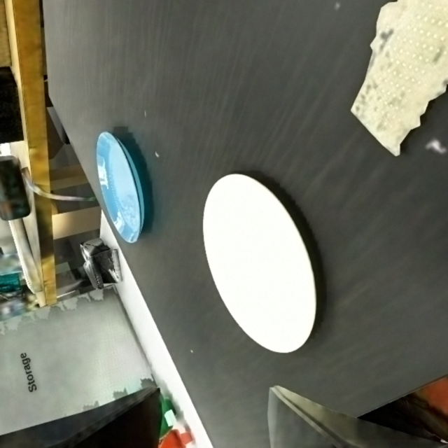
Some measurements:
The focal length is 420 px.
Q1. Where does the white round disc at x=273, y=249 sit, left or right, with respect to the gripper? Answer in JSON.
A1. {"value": "right"}

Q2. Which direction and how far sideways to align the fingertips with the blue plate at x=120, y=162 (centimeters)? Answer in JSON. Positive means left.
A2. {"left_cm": 8.7}

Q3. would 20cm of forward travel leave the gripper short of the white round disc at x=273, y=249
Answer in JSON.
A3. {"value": false}

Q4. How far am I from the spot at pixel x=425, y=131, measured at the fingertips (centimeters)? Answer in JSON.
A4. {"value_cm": 10.0}

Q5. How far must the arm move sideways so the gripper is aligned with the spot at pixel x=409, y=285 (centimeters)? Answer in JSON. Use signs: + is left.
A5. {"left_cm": -6.7}

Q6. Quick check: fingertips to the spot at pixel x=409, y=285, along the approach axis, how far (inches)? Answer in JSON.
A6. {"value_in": 1.6}

